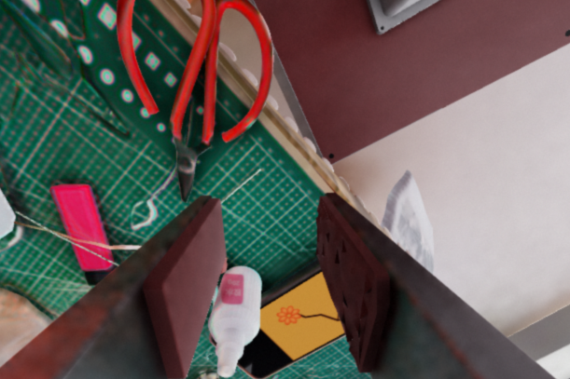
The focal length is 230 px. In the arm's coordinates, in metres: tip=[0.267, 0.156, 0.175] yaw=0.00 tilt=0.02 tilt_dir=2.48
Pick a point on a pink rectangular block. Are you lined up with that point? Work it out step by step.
Pink rectangular block: pixel (77, 197)
Where the gripper would land: (271, 174)
Gap right in the image ≈ -0.131 m
Gap up in the image ≈ -0.012 m
Image right, in the arm's axes = (cos(yaw), sin(yaw)) = (cos(0.00), sin(0.00)) = (1.000, 0.000)
Image up, in the arm's axes = (-sin(yaw), cos(yaw)) = (0.000, 1.000)
Move = gap right × image right + gap up × image up = -0.131 × (1.000, 0.000) + (-0.012) × (0.000, 1.000) = (-0.131, -0.012) m
New position = tip + move = (0.267, 0.156) + (-0.131, -0.012) = (0.136, 0.144) m
Length of the move = √((-0.131)² + (-0.012)²) = 0.132 m
Lined up (within 0.02 m)? 0.132 ≥ 0.02, so no
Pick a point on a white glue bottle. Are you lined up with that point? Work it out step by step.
White glue bottle: pixel (237, 299)
Where the gripper would land: (271, 174)
Gap right in the image ≈ -0.023 m
Gap up in the image ≈ -0.074 m
Image right, in the arm's axes = (cos(yaw), sin(yaw)) = (cos(0.00), sin(0.00)) = (1.000, 0.000)
Image up, in the arm's axes = (-sin(yaw), cos(yaw)) = (0.000, 1.000)
Move = gap right × image right + gap up × image up = -0.023 × (1.000, 0.000) + (-0.074) × (0.000, 1.000) = (-0.023, -0.074) m
New position = tip + move = (0.267, 0.156) + (-0.023, -0.074) = (0.244, 0.082) m
Length of the move = √((-0.023)² + (-0.074)²) = 0.077 m
Lined up (within 0.02 m)? 0.077 ≥ 0.02, so no
